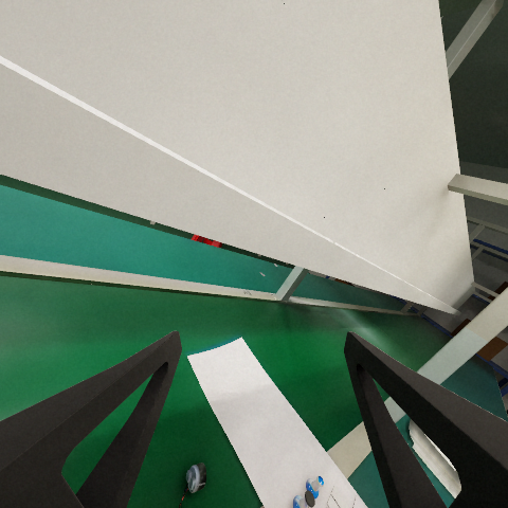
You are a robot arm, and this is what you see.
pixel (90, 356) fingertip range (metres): 0.327
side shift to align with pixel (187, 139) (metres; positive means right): -0.071
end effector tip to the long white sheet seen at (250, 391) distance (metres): 0.344
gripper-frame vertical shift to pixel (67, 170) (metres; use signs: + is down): -0.085
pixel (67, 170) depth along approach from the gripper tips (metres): 0.037
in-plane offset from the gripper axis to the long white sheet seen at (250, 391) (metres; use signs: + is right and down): (-0.027, 0.295)
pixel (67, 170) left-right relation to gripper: left
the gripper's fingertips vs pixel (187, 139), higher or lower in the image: lower
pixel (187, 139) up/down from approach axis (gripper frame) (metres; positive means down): -0.113
